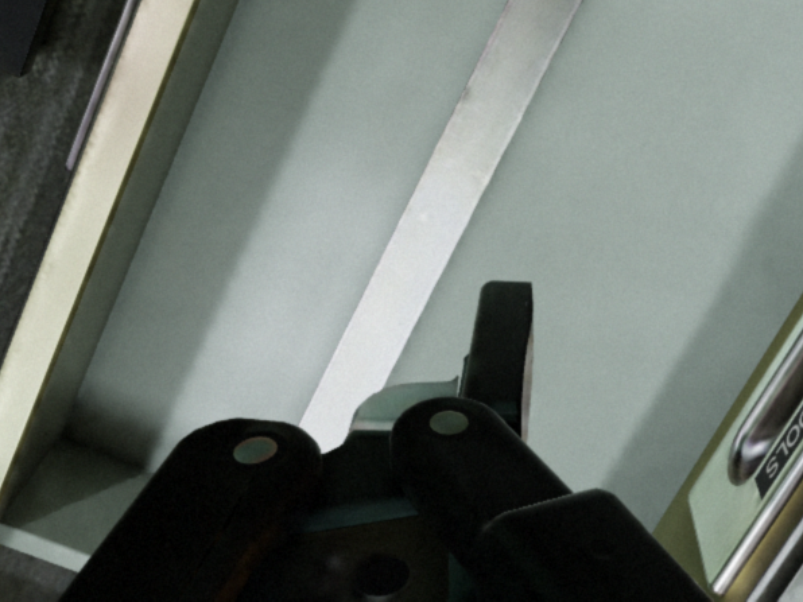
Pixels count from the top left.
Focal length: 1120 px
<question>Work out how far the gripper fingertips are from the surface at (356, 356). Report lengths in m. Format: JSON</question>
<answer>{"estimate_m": 0.333}</answer>
